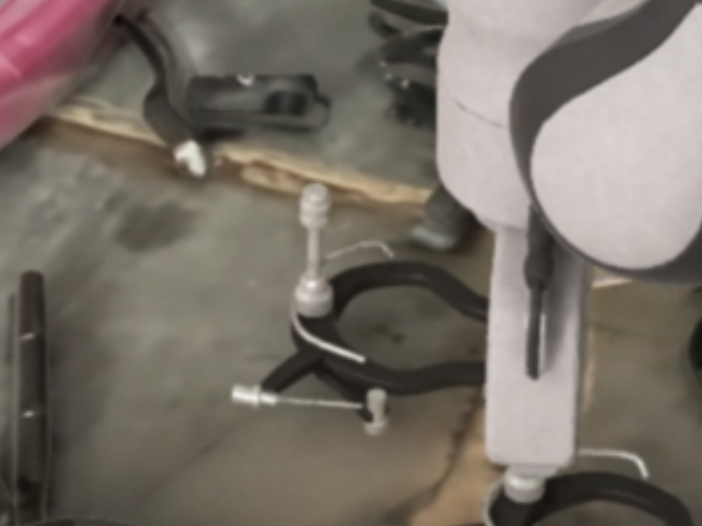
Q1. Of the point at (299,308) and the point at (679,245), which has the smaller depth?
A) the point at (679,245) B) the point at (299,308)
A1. A)

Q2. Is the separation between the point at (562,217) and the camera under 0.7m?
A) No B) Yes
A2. A)

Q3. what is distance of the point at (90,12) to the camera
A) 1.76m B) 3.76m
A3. A)

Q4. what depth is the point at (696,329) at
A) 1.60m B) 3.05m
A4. A)

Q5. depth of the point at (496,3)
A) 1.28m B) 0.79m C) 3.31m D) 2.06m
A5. A)

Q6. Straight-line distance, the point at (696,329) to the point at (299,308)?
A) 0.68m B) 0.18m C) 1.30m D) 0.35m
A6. B)

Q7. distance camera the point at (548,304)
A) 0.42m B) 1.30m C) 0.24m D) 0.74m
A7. B)

